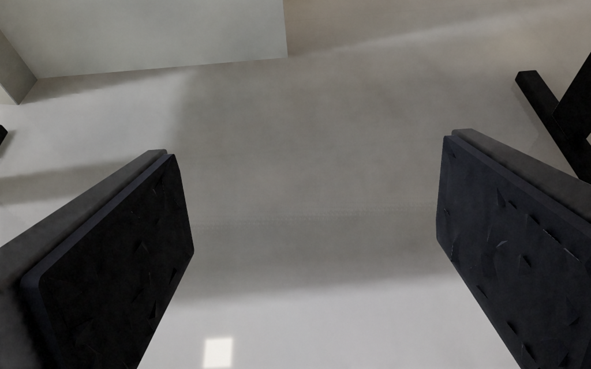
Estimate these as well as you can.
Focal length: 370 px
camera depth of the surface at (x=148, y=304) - 6.0 centimeters
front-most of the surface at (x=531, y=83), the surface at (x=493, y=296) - the surface at (x=493, y=296)
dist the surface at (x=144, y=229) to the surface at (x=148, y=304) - 1.2 centimeters
